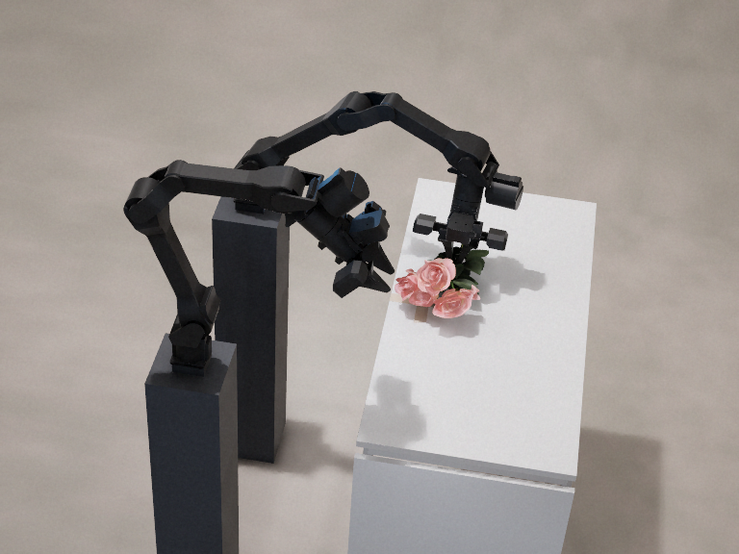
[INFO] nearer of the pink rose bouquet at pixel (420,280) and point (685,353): The pink rose bouquet at pixel (420,280)
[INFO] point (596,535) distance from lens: 3.3m
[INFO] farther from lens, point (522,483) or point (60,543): Point (60,543)
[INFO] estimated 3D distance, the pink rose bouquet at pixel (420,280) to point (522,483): 0.5m
